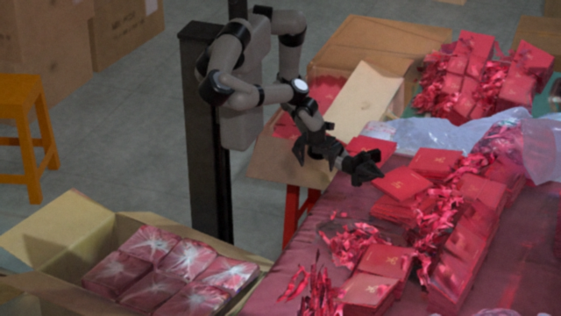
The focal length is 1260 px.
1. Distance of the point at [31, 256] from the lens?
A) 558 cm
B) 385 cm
B
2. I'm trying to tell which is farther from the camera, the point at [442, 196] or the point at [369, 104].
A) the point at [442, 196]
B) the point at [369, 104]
B
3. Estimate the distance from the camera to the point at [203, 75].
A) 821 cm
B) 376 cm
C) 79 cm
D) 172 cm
B
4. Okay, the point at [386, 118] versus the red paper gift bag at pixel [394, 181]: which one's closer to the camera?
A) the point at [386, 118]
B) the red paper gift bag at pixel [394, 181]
B
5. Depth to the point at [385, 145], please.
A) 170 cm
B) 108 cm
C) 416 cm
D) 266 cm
C
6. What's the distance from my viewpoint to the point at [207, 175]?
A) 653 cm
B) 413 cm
B
